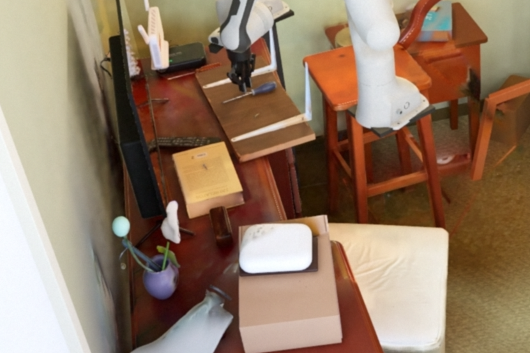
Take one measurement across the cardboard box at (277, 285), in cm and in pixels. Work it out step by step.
True span ≈ 22.0 cm
Opposite edges: (238, 290), (334, 278)
Span in pixels = √((334 - 238)² + (290 - 278)²) = 97 px
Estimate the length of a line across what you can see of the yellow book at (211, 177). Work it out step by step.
True span ≈ 15.8 cm
Opposite edges: (180, 186), (235, 171)
Span in pixels = √((235 - 180)² + (186 - 171)²) = 57 px
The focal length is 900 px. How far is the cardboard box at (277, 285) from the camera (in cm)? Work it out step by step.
Depth = focal length · true span / span in pixels = 900 · 22.0 / 97 = 204.1 cm
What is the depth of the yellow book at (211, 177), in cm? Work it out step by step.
Depth = focal length · true span / span in pixels = 900 · 15.8 / 57 = 249.5 cm
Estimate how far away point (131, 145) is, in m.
2.234
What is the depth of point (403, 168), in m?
3.549
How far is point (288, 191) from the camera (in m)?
2.950
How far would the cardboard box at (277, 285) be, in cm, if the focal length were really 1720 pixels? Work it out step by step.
Depth = focal length · true span / span in pixels = 1720 · 22.0 / 97 = 390.1 cm
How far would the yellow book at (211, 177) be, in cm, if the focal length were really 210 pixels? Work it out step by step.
Depth = focal length · true span / span in pixels = 210 · 15.8 / 57 = 58.2 cm
